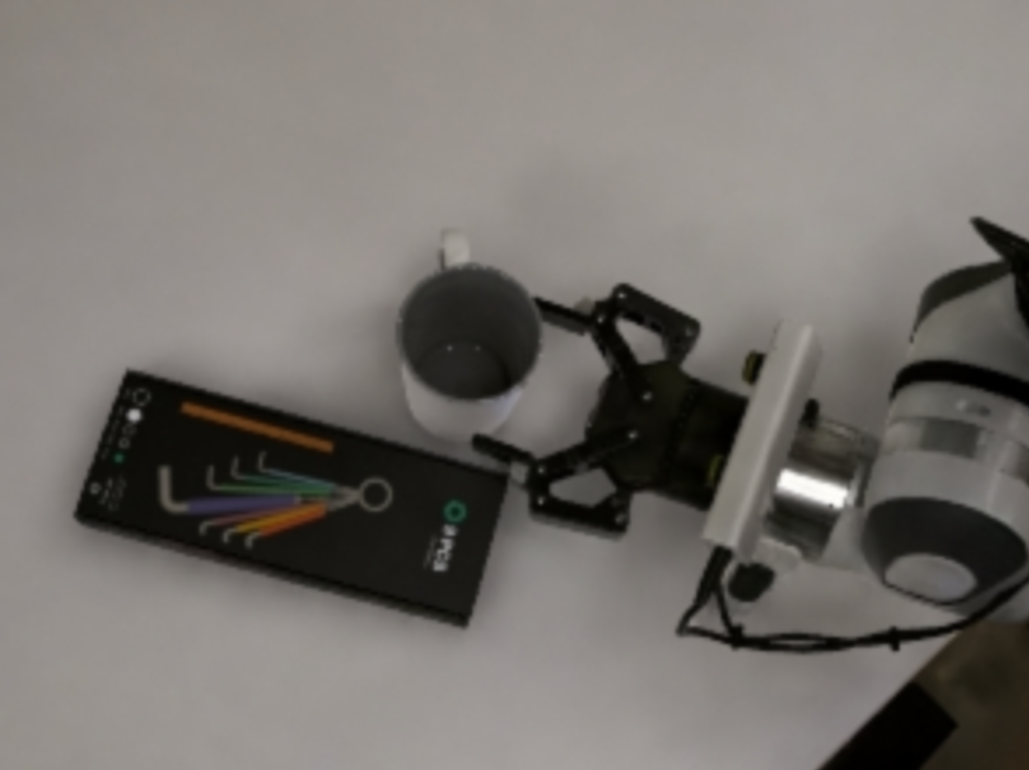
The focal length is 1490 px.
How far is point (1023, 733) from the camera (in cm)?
173.7
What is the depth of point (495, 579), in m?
0.95
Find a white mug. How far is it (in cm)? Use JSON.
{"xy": [463, 313], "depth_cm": 93.2}
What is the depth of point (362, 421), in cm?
96.2
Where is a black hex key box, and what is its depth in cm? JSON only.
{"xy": [425, 540], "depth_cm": 91.7}
